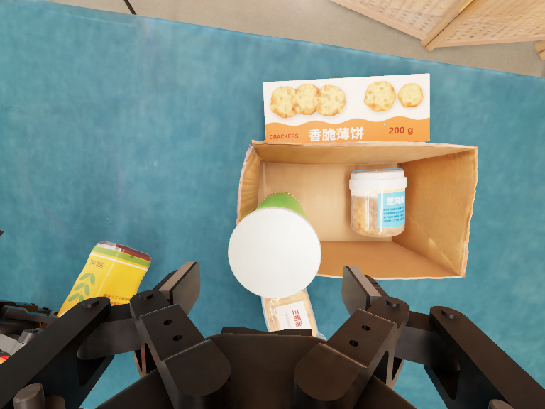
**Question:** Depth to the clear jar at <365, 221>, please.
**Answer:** about 328 millimeters

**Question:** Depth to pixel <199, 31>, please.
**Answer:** about 372 millimeters

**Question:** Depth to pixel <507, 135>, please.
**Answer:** about 370 millimeters

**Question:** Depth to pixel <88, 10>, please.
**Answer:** about 376 millimeters

